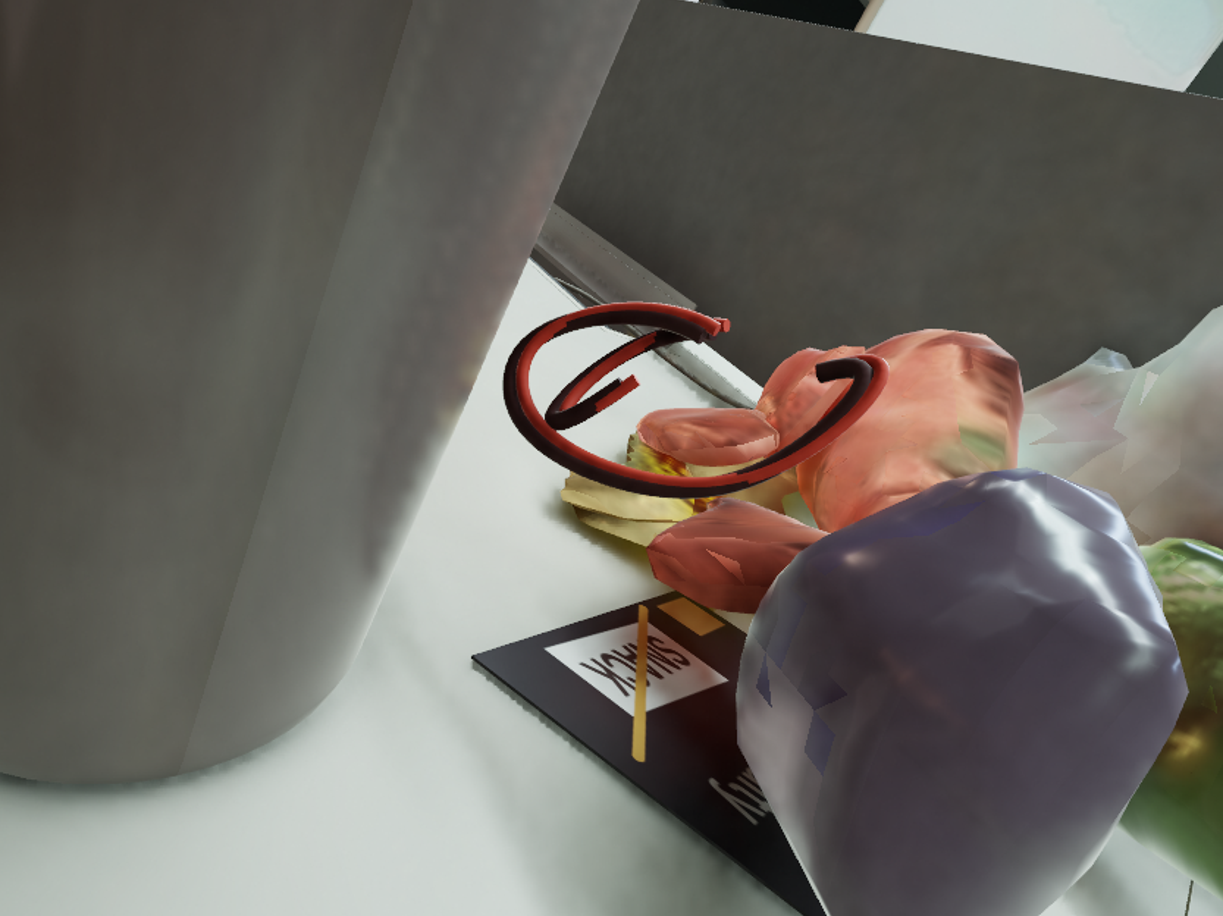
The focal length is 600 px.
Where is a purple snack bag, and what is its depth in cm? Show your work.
Pixel: (1029, 715)
Endpoints: (776, 819), (1165, 617)
Apparent span = √((1165 − 776)² + (819 − 617)²) = 438 px
True span ≈ 7.5 cm
Distance from the camera = focal length × true span ÷ apparent span = 600 × 7.5 ÷ 438 = 10.3 cm
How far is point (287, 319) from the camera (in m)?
0.067
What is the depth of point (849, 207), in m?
0.550
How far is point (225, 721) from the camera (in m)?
0.097
